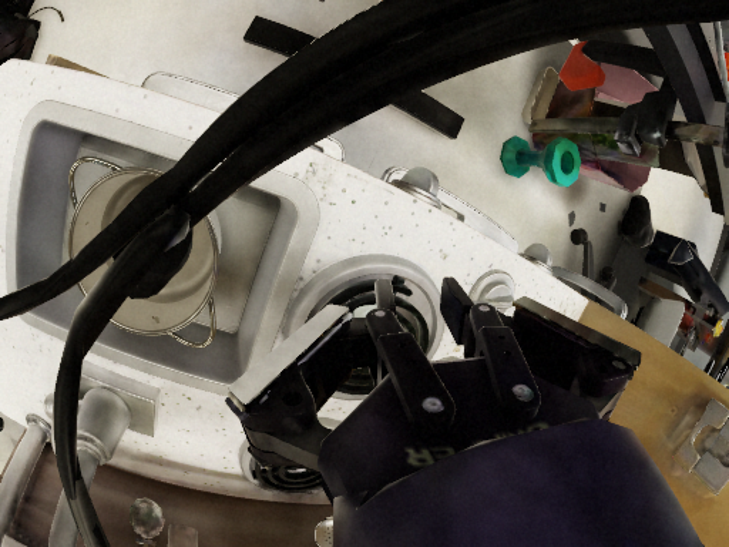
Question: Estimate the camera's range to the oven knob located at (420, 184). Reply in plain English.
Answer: Looks like 26.9 centimetres.

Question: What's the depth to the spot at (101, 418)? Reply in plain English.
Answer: Close to 16.2 centimetres.

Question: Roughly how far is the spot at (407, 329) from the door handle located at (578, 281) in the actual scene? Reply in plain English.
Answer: That's roughly 33.0 centimetres.

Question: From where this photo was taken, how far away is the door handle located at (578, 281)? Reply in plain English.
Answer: Maybe 39.9 centimetres.

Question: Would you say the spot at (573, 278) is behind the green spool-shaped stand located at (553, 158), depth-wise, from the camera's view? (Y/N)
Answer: N

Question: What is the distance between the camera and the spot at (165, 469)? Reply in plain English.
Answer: 25.2 centimetres from the camera.

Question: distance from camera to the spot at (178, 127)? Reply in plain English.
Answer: Roughly 16.1 centimetres.

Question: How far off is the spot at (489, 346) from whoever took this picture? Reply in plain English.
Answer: About 9.5 centimetres.

